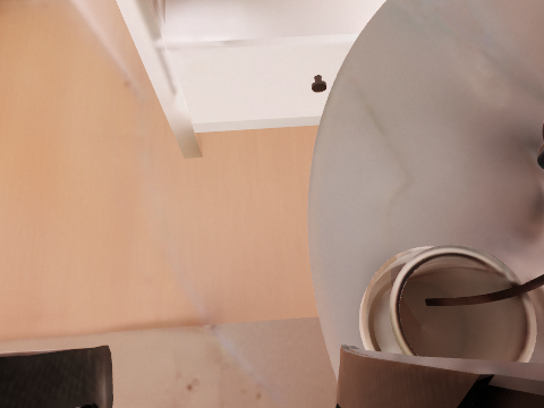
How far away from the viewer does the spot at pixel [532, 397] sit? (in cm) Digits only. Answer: 2
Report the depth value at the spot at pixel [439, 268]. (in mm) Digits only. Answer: 296
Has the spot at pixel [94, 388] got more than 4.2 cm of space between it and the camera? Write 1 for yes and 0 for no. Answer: 1
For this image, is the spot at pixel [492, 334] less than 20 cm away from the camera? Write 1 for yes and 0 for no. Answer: 0
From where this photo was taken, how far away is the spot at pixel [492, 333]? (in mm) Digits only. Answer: 284
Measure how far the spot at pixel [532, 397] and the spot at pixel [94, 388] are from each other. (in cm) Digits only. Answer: 7
